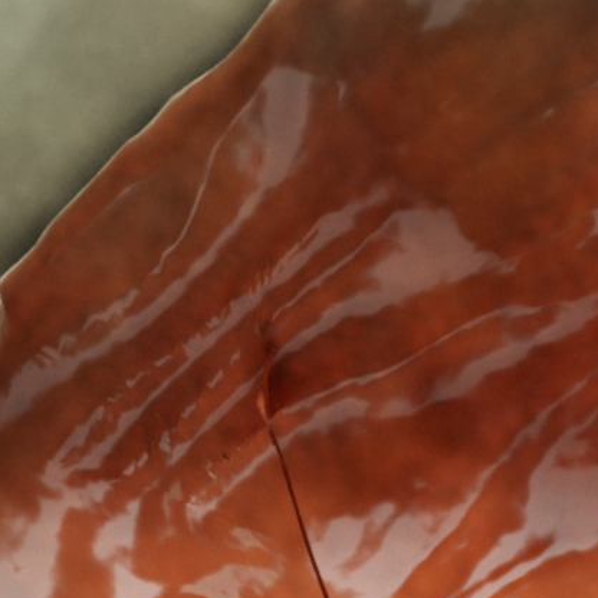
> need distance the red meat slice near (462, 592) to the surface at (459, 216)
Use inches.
1.1 in
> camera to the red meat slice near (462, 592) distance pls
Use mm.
69 mm
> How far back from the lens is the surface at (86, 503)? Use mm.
70 mm
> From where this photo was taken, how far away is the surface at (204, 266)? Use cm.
6.8 cm
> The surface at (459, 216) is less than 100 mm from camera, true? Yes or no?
yes
